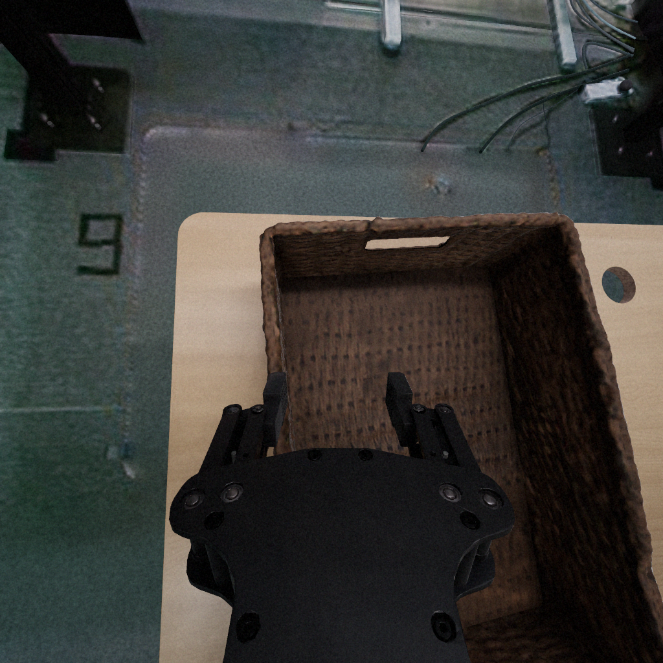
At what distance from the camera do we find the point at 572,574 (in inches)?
10.63

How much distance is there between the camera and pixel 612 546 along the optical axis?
23.4 centimetres

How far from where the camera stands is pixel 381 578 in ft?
0.206

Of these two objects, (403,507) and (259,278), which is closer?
(403,507)

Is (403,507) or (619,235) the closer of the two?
(403,507)

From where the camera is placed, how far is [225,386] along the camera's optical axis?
1.016ft

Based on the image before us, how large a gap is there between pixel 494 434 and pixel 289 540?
0.328 meters

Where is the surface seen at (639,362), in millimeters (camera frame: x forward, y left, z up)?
(372, -387, -40)

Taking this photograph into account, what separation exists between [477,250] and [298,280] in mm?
188

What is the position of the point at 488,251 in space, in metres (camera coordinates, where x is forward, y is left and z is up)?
(0.306, -0.162, 0.083)

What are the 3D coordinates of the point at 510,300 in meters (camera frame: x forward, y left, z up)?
(0.327, -0.198, 0.035)

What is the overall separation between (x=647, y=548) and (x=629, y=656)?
9.7 centimetres

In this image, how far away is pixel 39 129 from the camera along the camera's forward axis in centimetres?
91.5

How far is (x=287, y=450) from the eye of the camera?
0.194m

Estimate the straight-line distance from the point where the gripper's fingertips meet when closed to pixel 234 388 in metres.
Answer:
0.197

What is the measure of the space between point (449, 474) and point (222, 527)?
6.3cm

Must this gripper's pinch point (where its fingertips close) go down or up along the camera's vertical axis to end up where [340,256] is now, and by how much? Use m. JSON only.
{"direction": "up", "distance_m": 0.102}

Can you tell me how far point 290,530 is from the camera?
7.2 cm

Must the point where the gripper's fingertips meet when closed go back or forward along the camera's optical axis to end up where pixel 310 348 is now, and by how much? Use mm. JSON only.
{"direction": "forward", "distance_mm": 172}

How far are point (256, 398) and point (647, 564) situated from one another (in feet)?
1.097

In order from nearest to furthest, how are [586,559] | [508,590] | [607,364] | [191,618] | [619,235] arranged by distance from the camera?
[607,364] < [586,559] < [191,618] < [508,590] < [619,235]

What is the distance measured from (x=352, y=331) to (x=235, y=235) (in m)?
0.171

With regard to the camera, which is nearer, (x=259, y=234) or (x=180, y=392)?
(x=180, y=392)

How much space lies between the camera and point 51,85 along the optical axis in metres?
0.863

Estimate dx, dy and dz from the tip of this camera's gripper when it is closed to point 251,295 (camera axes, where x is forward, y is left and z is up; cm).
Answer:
(18.1, 9.1, 6.9)

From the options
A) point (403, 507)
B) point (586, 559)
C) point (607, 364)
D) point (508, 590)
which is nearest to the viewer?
point (403, 507)

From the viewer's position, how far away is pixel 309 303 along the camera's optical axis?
12.79 inches
